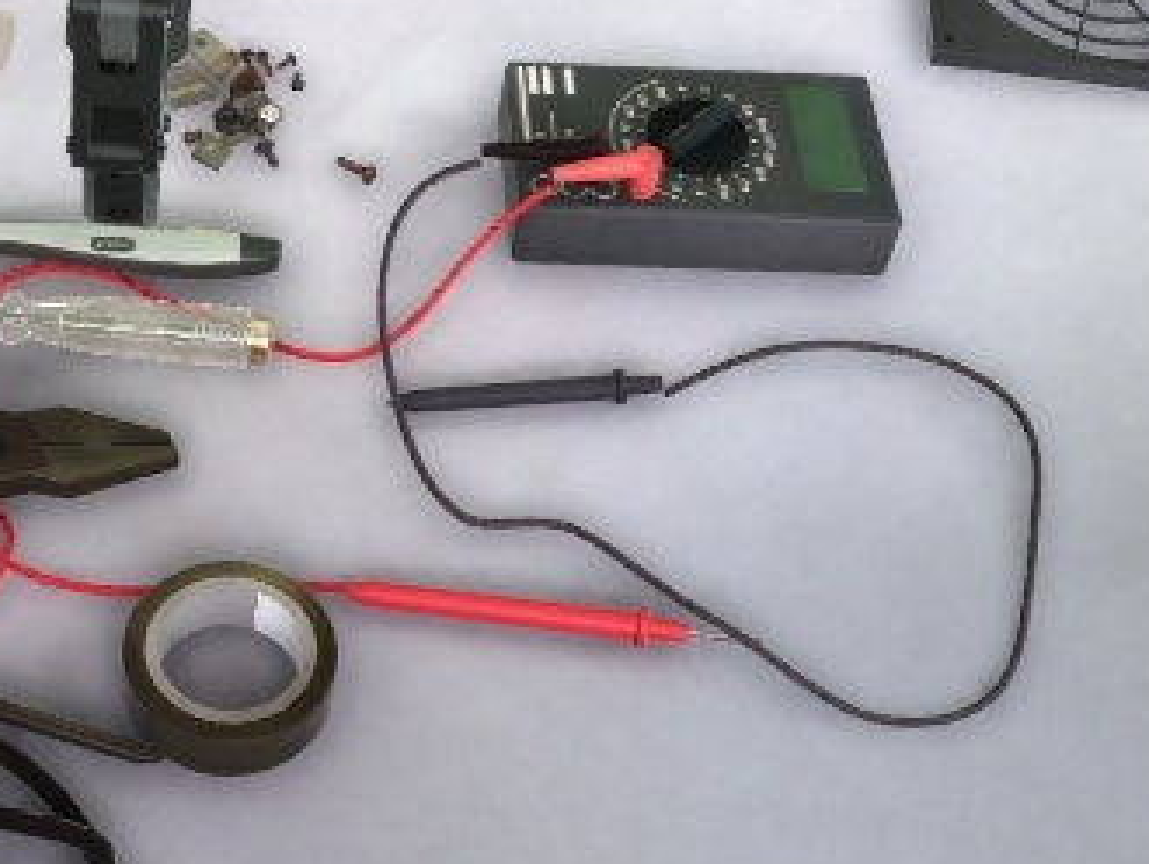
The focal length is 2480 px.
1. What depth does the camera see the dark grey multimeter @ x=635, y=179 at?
32.9 in
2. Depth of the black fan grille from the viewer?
37.1 in
